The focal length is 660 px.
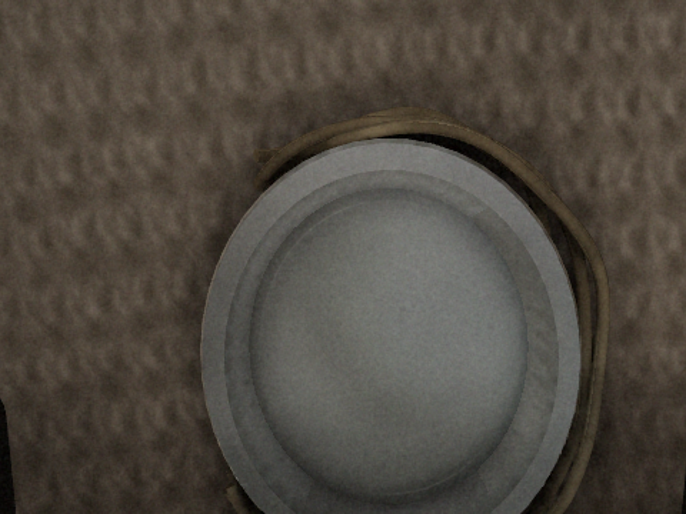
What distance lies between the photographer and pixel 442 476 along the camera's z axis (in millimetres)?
119

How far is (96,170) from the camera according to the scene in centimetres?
11.4

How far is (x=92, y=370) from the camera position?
0.120 m

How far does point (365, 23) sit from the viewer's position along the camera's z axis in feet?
0.358

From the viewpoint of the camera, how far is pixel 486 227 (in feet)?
0.355

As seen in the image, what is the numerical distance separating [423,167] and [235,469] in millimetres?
58

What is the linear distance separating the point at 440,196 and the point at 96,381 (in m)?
0.070

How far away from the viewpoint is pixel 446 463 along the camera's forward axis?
118 mm

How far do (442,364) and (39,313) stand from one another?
72 mm

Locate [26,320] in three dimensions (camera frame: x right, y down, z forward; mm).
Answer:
(-57, 11, 119)

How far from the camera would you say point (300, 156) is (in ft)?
0.343

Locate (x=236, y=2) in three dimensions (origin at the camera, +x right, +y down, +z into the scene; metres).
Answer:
(-0.018, -0.042, 0.109)

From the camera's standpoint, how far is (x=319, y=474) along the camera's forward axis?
0.118m
